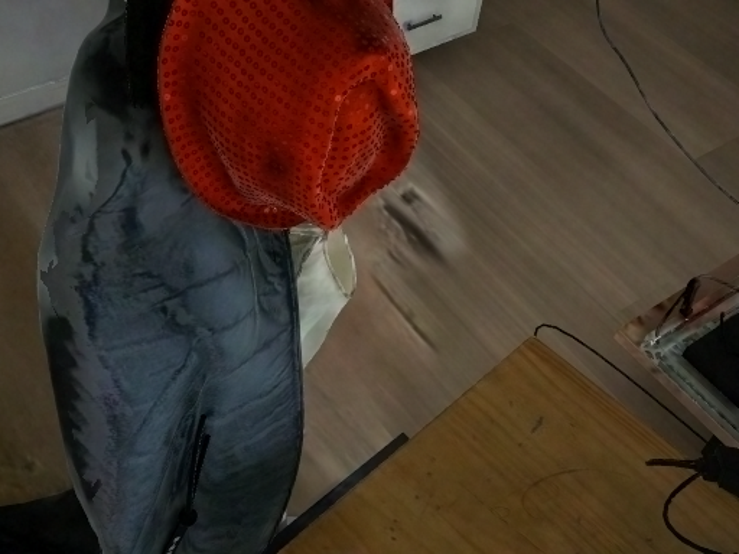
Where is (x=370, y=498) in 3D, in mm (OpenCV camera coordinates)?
(1, 239, 955)

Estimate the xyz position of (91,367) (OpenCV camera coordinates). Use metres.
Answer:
(-0.250, 0.081, 0.795)

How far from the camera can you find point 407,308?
92.19 inches

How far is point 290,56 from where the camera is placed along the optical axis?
1.856ft

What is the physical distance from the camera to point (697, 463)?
2.504ft

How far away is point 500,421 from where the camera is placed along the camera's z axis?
102.9 centimetres

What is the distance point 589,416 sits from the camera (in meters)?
1.044

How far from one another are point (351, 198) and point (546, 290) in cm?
180.6

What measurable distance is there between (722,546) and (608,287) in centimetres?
154.7

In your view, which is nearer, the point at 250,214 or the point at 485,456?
the point at 250,214

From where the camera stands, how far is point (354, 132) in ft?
1.987

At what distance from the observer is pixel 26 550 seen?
1754 mm

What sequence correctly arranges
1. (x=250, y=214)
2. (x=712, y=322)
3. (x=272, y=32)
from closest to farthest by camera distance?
(x=272, y=32) → (x=250, y=214) → (x=712, y=322)

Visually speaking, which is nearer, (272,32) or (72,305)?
(272,32)

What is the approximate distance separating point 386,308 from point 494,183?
1.976ft

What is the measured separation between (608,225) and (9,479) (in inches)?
68.52

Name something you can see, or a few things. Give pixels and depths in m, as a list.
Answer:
- red hat (312, 142): 0.583 m

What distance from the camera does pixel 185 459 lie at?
945 millimetres
